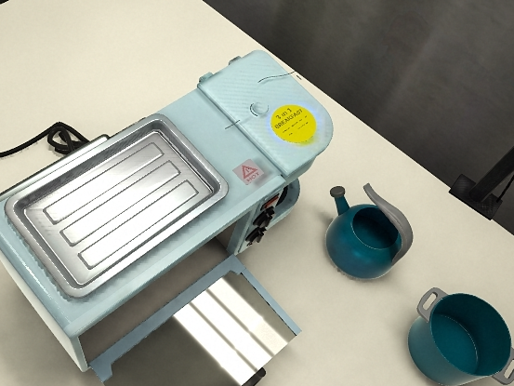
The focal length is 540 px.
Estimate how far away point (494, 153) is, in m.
1.08
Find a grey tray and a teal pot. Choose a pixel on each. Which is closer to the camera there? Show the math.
Grey tray: pixel (86, 195), depth ~ 63.1 cm
Teal pot: pixel (448, 330), depth ~ 81.3 cm
Comparison: 63.1 < 81.3
Answer: grey tray
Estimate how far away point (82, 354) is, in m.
0.63
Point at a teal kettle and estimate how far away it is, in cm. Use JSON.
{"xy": [355, 239], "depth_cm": 79.7}
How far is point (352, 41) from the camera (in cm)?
119.2
